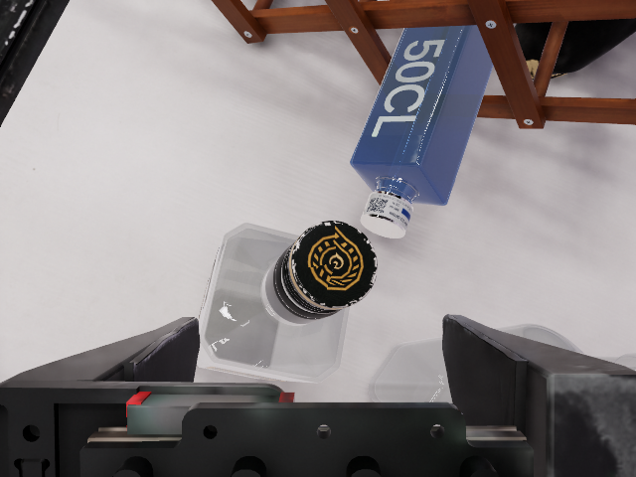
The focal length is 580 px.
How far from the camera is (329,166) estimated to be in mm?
497

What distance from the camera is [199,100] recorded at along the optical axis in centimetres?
48.2

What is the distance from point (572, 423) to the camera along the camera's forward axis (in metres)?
0.120

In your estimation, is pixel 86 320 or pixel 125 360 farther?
pixel 86 320

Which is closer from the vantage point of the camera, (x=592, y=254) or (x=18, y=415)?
(x=18, y=415)

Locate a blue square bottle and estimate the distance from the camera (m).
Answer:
(424, 77), 0.425 m

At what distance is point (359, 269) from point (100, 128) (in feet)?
1.125

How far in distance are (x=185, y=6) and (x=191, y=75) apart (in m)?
0.064

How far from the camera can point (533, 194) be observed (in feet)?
1.775

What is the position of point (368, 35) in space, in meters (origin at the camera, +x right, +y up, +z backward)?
(0.037, 0.152, -0.434)

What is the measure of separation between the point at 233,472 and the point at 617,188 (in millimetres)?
567

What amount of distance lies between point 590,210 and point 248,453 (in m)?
0.530

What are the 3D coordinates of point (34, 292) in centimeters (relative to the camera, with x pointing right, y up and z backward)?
(-20.4, -3.9, -41.7)

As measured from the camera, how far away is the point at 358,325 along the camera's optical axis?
0.470 metres

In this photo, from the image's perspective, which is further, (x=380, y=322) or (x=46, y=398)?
(x=380, y=322)

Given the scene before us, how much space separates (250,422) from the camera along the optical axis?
0.334ft

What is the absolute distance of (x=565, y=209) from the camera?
1.791 feet

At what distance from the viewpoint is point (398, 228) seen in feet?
1.336
